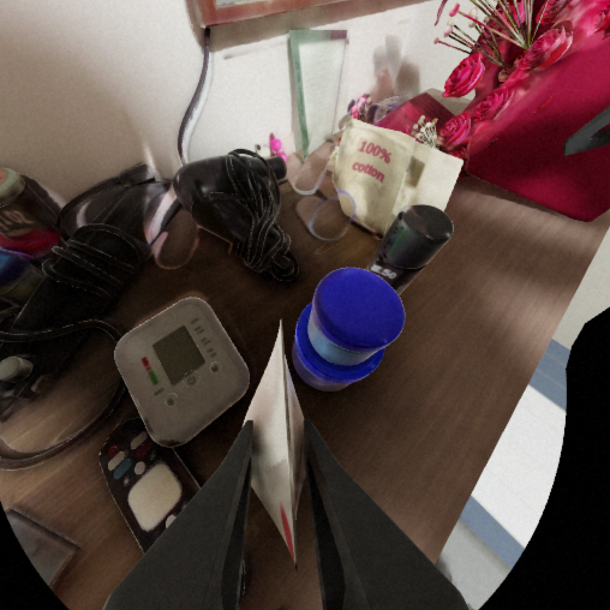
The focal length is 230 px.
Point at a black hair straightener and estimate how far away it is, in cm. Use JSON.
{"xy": [117, 244], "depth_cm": 28.8}
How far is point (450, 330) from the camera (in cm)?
27.2
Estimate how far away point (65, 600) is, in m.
0.16
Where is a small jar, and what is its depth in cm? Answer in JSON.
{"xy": [15, 293], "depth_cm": 23.5}
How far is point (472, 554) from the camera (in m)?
0.58
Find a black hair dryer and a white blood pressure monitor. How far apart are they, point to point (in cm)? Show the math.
Black hair dryer: pixel (211, 193), depth ≈ 29.7 cm
White blood pressure monitor: pixel (183, 364), depth ≈ 21.4 cm
Offset in the image plane ≈ 18.9 cm
Depth offset = 29.7 − 21.4 = 8.3 cm
Straight-line distance = √(offset in the image plane² + depth offset²) = √(18.9² + 8.3²) = 20.6 cm
